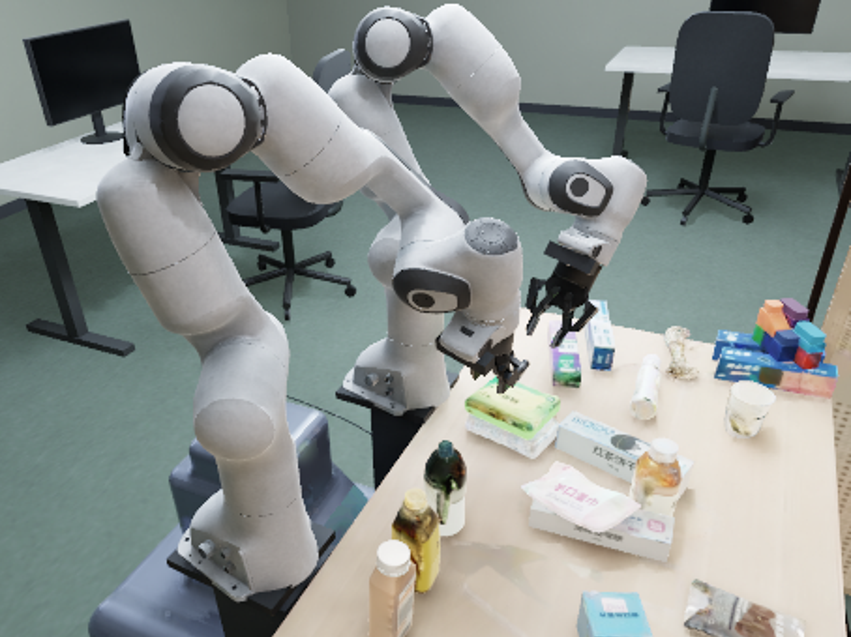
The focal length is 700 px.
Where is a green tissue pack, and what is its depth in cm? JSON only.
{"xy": [525, 420], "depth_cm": 124.0}
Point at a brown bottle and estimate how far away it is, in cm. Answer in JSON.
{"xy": [387, 626], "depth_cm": 91.9}
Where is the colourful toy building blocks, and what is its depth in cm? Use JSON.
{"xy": [776, 345], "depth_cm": 140.7}
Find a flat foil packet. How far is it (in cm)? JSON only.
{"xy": [748, 630], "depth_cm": 93.7}
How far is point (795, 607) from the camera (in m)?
0.985
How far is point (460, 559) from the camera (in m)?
1.083
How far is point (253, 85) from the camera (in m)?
0.728
